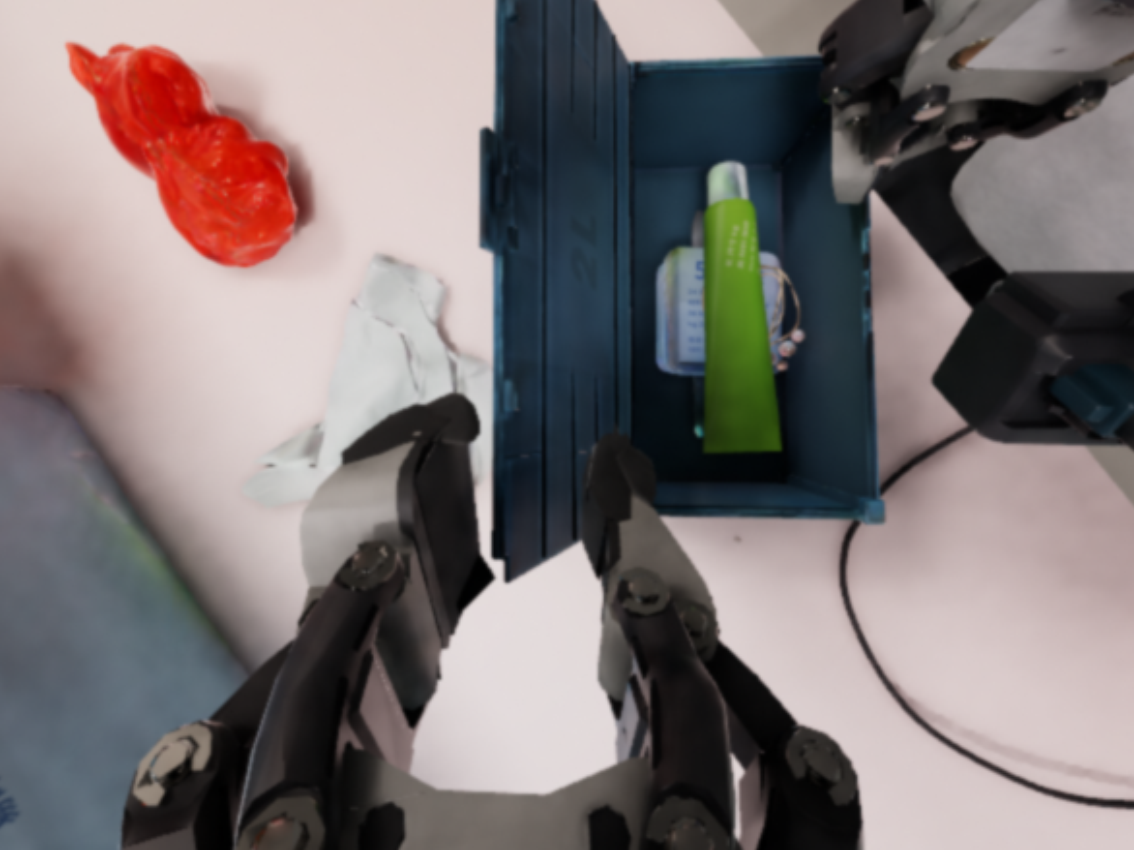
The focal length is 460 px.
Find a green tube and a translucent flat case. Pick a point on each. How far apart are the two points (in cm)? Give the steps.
Green tube: at (730, 359), depth ≈ 24.1 cm
Translucent flat case: at (678, 320), depth ≈ 25.1 cm
Gap in the image plane ≈ 3.3 cm
Depth gap = 25.1 - 24.1 = 1.0 cm
Distance = √(gap in the image plane² + depth gap²) = √(3.3² + 1.0²) = 3.4 cm
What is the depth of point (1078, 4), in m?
0.106
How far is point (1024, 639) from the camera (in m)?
0.270
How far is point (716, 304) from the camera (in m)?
0.243
